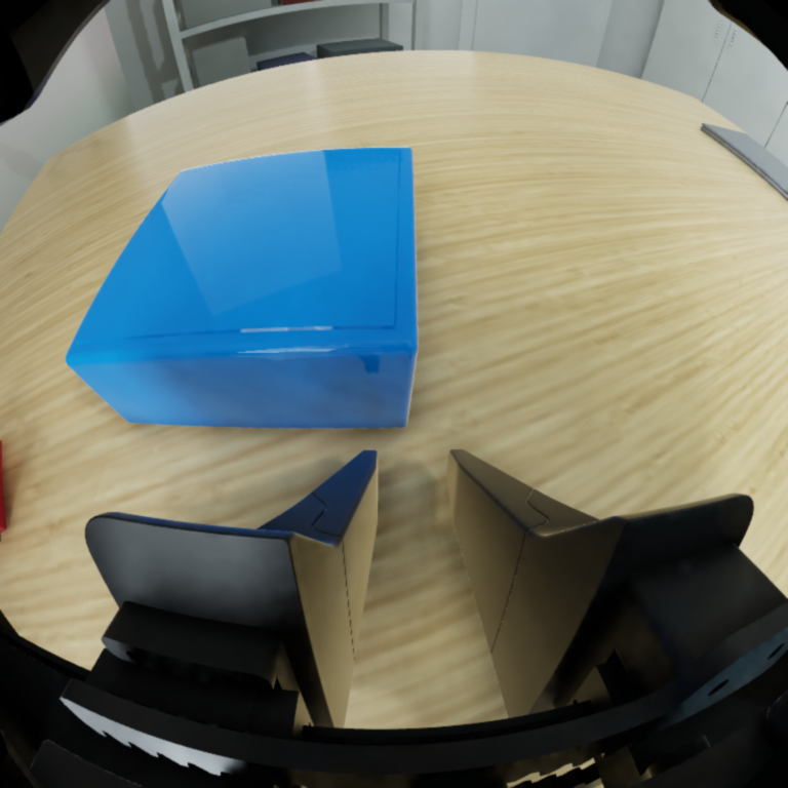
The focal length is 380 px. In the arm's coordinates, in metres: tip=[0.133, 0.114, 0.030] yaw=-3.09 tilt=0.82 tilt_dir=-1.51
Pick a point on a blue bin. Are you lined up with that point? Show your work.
Blue bin: pixel (234, 253)
Going straight down, the gripper lands at: (410, 477)
Gap right in the picture ≈ -0.053 m
Gap up in the picture ≈ 0.055 m
Picture right, in the arm's axes = (cos(yaw), sin(yaw)) = (cos(-3.09), sin(-3.09)) = (-0.999, -0.052)
Picture up, in the arm's axes = (-sin(yaw), cos(yaw)) = (0.052, -0.999)
Move = gap right * picture right + gap up * picture up = -0.053 * (-0.999, -0.052) + 0.055 * (0.052, -0.999) = (0.056, -0.052) m
New position = tip + move = (0.133, 0.114) + (0.056, -0.052) = (0.189, 0.062) m
Distance to move = sqrt(0.056^2 + (-0.052)^2) = 0.076 m
Lined up (within 0.02 m)? 0.076 >= 0.02, so no
